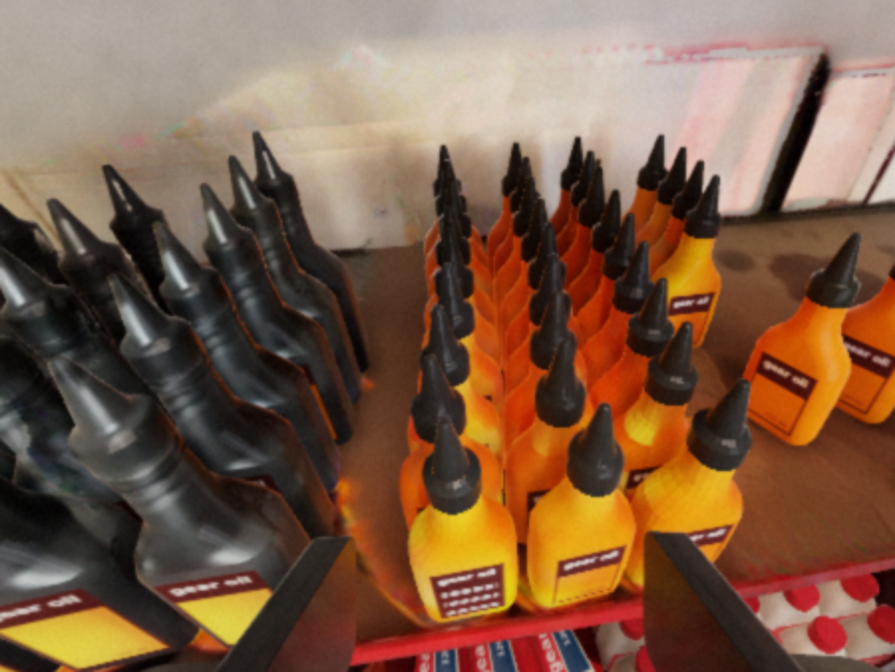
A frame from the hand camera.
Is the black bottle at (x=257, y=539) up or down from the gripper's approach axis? down
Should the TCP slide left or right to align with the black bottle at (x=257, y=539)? left
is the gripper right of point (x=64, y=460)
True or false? true
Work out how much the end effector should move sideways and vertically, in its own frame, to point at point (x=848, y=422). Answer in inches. right by 10.9 inches and down by 1.4 inches
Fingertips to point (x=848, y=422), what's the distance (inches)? about 15.4 inches
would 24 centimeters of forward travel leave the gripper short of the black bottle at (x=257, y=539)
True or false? false
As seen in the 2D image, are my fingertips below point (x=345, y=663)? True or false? false
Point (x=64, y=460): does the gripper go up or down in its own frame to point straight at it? down
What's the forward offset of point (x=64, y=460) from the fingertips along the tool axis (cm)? about 11.8 centimeters
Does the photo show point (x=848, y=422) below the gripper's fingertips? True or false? false
